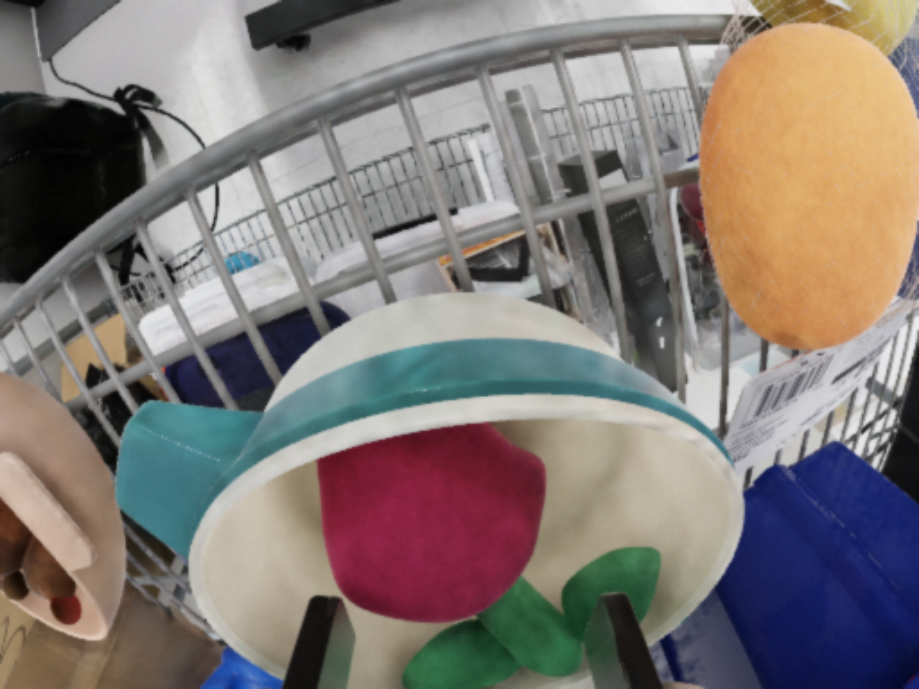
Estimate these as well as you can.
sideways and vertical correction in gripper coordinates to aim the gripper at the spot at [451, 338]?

Move 0.4 centimeters to the left and 6.6 centimeters up.

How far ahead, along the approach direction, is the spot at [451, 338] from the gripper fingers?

0.8 centimeters.

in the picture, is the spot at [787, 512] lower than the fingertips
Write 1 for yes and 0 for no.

0.

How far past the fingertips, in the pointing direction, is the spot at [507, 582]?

Approx. 0.8 centimeters.

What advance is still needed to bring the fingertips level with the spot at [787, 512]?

I'd say 3.3 centimeters.

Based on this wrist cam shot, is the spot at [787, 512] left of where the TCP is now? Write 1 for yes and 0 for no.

0

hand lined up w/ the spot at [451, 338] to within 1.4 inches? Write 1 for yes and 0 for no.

0

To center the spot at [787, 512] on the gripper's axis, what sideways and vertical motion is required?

In the end effector's frame, pointing the fingers straight at the spot at [787, 512] calls for a shift of 13.0 centimeters to the right and 1.6 centimeters down.

